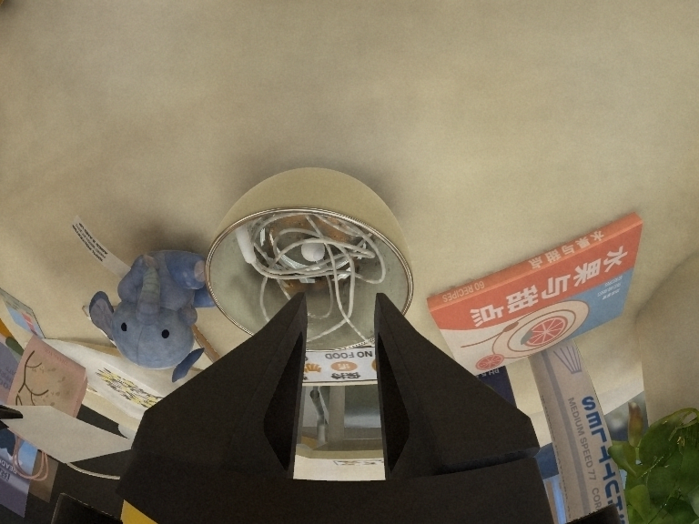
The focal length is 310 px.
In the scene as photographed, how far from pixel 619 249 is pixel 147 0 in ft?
1.262

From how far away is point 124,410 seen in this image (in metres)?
0.570

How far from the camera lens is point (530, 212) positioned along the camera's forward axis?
194 millimetres

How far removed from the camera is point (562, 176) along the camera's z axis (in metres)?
0.172

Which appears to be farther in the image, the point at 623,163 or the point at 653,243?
the point at 653,243

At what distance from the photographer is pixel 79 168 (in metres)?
0.164

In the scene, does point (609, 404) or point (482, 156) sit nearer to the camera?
point (482, 156)

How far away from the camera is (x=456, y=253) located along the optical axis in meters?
0.221

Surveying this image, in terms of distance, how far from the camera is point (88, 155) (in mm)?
158

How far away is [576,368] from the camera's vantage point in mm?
263

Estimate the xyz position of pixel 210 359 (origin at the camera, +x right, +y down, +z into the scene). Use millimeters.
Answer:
(-159, 112, 314)

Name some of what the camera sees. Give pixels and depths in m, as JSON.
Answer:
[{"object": "small picture card", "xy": [20, 316], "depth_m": 0.323}, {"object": "blue plush toy", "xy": [160, 322], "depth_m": 0.179}, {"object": "white wired earphones", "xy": [243, 236], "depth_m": 0.146}]

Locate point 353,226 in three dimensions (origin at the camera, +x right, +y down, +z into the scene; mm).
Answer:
(2, -19, 168)

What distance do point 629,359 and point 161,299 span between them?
72.3cm

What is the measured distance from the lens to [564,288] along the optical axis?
0.748 feet

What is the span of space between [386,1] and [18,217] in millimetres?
391

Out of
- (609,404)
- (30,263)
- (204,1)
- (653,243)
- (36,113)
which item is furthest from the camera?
(609,404)

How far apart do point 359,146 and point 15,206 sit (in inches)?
13.97
